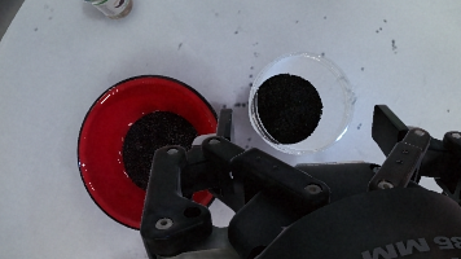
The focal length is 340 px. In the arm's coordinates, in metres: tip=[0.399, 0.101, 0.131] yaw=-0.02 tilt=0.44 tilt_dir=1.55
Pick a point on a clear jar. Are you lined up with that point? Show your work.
Clear jar: pixel (339, 113)
Where the gripper would land: (287, 115)
Offset right in the image ≈ 0.030 m
Offset up in the image ≈ 0.000 m
Image right, in the arm's axes = (cos(yaw), sin(yaw)) = (cos(-0.02), sin(-0.02)) = (1.000, -0.020)
Image up, in the arm's axes = (-sin(yaw), cos(yaw)) = (0.020, 1.000)
Move = offset right · image right + offset up · image up = 0.030 · (1.000, -0.020) + 0.000 · (0.020, 1.000) = (0.030, -0.001) m
New position = tip + move = (0.399, 0.101) + (0.030, -0.001) = (0.429, 0.100) m
Length of the move = √(0.030² + (-0.001)²) = 0.030 m
Lined up (within 0.02 m)? 0.030 ≥ 0.02, so no
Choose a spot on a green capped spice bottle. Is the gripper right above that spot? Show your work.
Green capped spice bottle: pixel (113, 5)
Where the gripper would land: (287, 115)
Offset right in the image ≈ -0.172 m
Offset up in the image ≈ 0.136 m
Image right, in the arm's axes = (cos(yaw), sin(yaw)) = (cos(-0.02), sin(-0.02)) = (1.000, -0.020)
Image up, in the arm's axes = (-sin(yaw), cos(yaw)) = (0.020, 1.000)
Move = offset right · image right + offset up · image up = -0.172 · (1.000, -0.020) + 0.136 · (0.020, 1.000) = (-0.169, 0.139) m
New position = tip + move = (0.399, 0.101) + (-0.169, 0.139) = (0.230, 0.240) m
Length of the move = √((-0.169)² + 0.139²) = 0.219 m
Lined up (within 0.02 m)? 0.219 ≥ 0.02, so no
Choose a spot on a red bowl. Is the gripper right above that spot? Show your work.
Red bowl: pixel (122, 102)
Where the gripper would land: (287, 115)
Offset right in the image ≈ -0.166 m
Offset up in the image ≈ 0.027 m
Image right, in the arm's axes = (cos(yaw), sin(yaw)) = (cos(-0.02), sin(-0.02)) = (1.000, -0.020)
Image up, in the arm's axes = (-sin(yaw), cos(yaw)) = (0.020, 1.000)
Move = offset right · image right + offset up · image up = -0.166 · (1.000, -0.020) + 0.027 · (0.020, 1.000) = (-0.165, 0.030) m
New position = tip + move = (0.399, 0.101) + (-0.165, 0.030) = (0.234, 0.131) m
Length of the move = √((-0.165)² + 0.030²) = 0.168 m
Lined up (within 0.02 m)? 0.168 ≥ 0.02, so no
